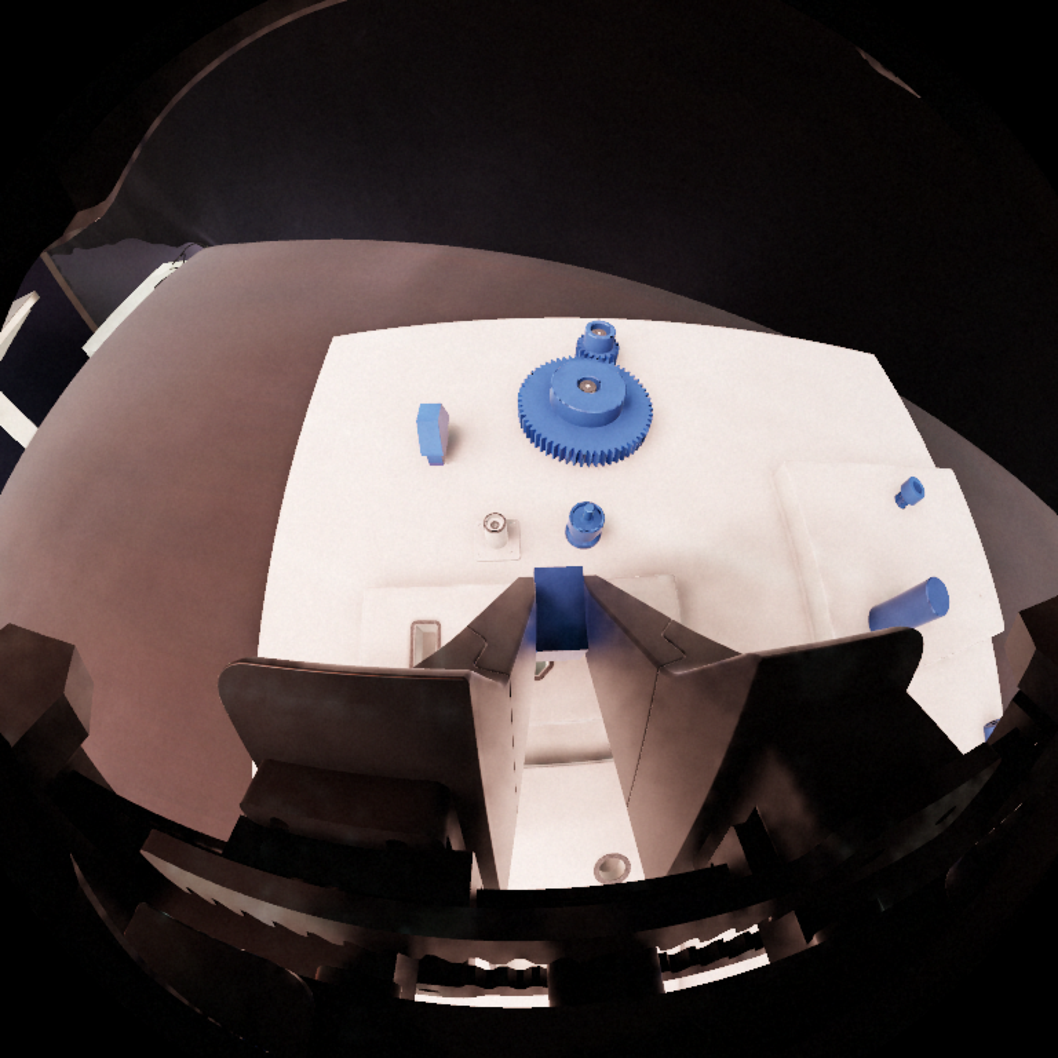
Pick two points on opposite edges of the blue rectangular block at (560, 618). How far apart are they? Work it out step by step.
Real size ≈ 2.4 cm
Edge pixels: (559, 566), (562, 661)
Apparent size = sqrt((562 - 559)^2 + (661 - 566)^2) = 95 px
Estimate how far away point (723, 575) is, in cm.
16.4
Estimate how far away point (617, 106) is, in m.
0.369
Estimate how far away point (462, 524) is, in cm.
17.3
